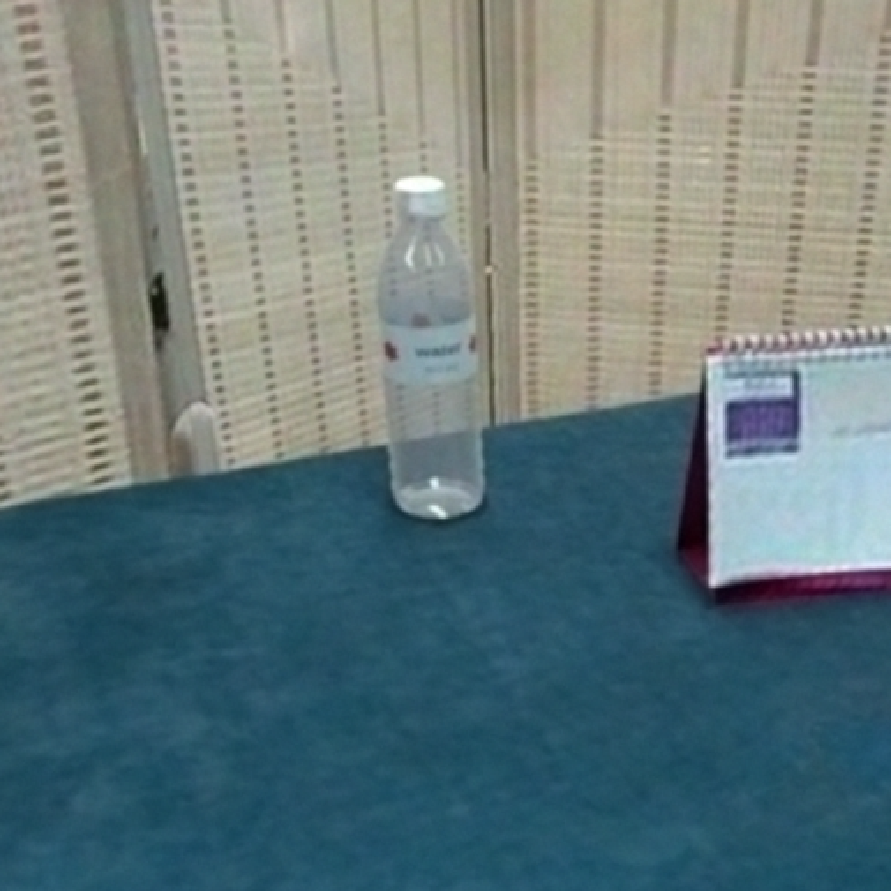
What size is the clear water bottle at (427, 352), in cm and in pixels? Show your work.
Real size ≈ 19.6 cm
Endpoints: (420, 224), (437, 516)
Size in pixels = √((437 - 420)² + (516 - 224)²) = 292 px
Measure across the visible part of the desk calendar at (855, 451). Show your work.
Real size ≈ 16.8 cm
Endpoints: (848, 330), (865, 590)
Size in pixels = √((865 - 848)² + (590 - 330)²) = 261 px
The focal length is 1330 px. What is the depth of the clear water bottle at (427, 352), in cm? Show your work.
Distance = focal length · real size / size in pixels = 1330 · 19.6 / 292 = 89.3 cm
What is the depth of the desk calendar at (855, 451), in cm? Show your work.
Distance = focal length · real size / size in pixels = 1330 · 16.8 / 261 = 85.6 cm
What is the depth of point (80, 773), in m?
0.681
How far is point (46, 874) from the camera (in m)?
0.619
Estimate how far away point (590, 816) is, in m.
0.662
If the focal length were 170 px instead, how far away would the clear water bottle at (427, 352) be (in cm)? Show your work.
Distance = focal length · real size / size in pixels = 170 · 19.6 / 292 = 11.4 cm
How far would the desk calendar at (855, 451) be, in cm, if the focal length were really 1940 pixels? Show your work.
Distance = focal length · real size / size in pixels = 1940 · 16.8 / 261 = 124.9 cm
